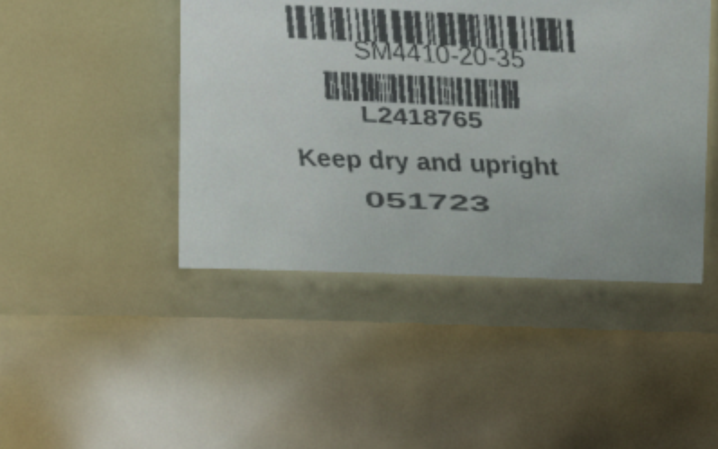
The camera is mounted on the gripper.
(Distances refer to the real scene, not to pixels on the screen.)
Give me the direct distance from pixel (x=540, y=284) to pixel (x=202, y=53). Tell me briefly.
Going straight from pixel (x=540, y=284) to pixel (x=202, y=53) covers 2.3 in.
What's the distance to pixel (x=561, y=309) from the camera position? Tell me briefly.
The camera depth at pixel (x=561, y=309) is 6.2 in.
Pixel (x=574, y=208) is how far from the camera? Tell me briefly.
The camera is separated from pixel (x=574, y=208) by 6.1 in.
Pixel (x=170, y=175) — depth? Tell me briefly.
The depth of pixel (x=170, y=175) is 6.3 in.
Less than 8.5 in from the camera: is that where pixel (x=202, y=53) is? Yes or no?
Yes.
